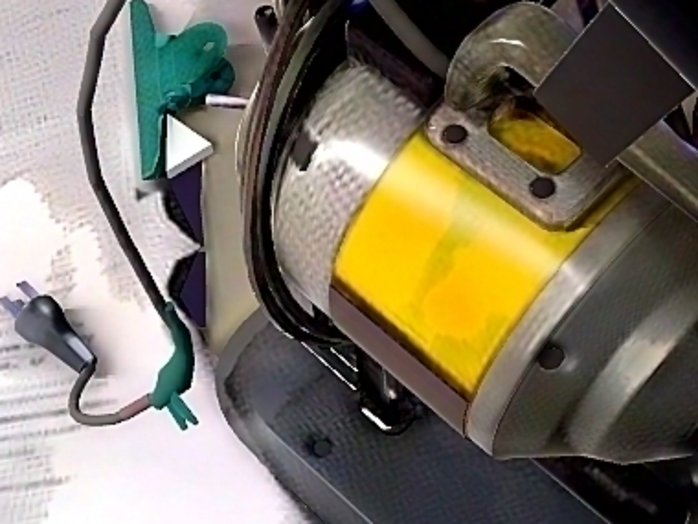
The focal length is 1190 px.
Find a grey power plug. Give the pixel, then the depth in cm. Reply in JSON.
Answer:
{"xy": [43, 330], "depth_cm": 63.3}

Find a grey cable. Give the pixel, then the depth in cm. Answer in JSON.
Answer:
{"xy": [168, 387], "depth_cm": 55.5}

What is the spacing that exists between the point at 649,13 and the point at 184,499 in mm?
472

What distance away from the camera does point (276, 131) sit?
365mm

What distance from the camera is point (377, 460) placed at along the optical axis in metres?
0.60

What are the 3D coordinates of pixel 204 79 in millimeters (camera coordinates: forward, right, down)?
(739, -89, -112)

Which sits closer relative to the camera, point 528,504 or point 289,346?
point 528,504

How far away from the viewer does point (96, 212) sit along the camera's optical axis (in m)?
0.70

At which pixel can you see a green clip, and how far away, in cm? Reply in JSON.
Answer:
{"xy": [166, 74], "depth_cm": 72.0}

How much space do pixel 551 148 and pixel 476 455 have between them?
29.5 centimetres

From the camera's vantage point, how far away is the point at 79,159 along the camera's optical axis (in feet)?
2.35

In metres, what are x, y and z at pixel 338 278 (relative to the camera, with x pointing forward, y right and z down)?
(0.364, -0.003, 0.005)

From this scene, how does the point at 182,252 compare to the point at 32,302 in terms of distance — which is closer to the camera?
the point at 32,302

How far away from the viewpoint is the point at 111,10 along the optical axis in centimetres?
39.7

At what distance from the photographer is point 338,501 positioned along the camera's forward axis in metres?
0.59

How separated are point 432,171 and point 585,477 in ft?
0.58

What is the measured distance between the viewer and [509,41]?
0.30 meters

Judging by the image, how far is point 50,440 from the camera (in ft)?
2.05

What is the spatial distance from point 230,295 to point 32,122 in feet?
0.58

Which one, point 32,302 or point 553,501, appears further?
point 32,302
